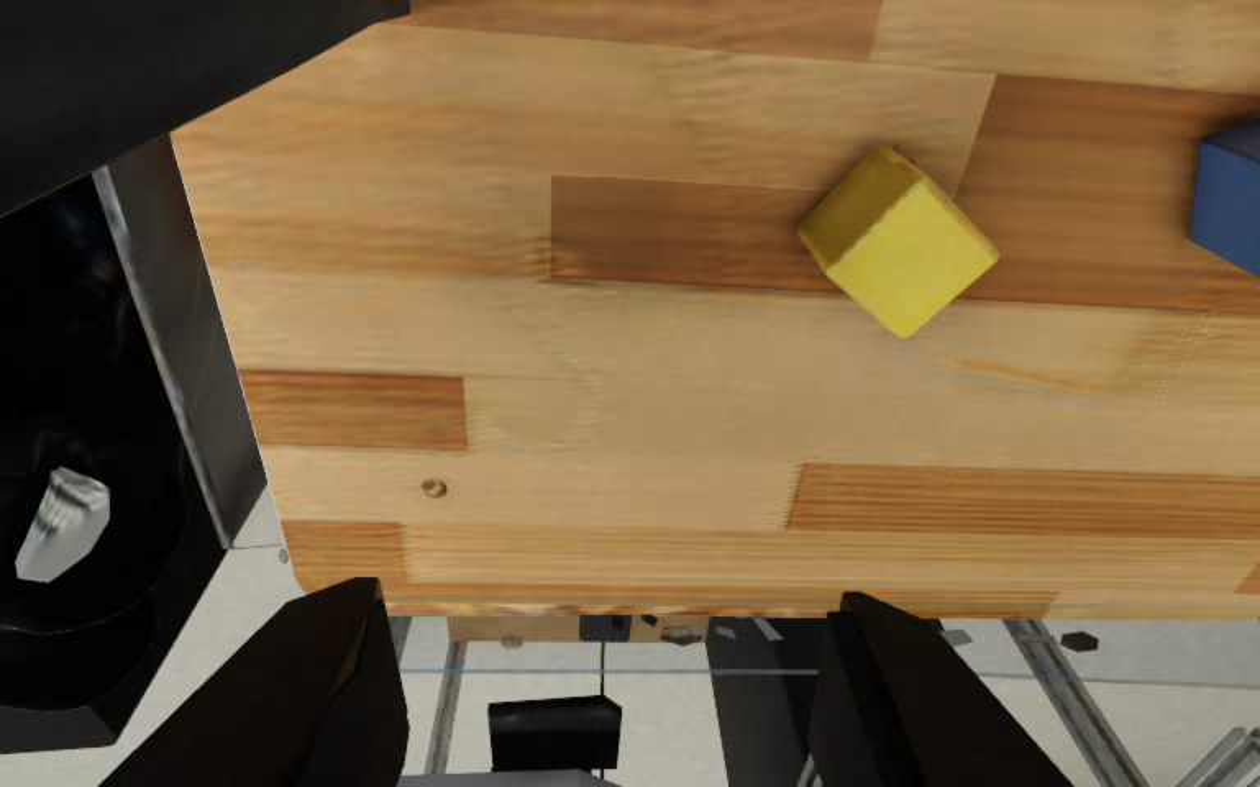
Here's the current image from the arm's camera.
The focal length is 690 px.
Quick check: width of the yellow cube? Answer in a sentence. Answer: My estimate is 0.039 m.
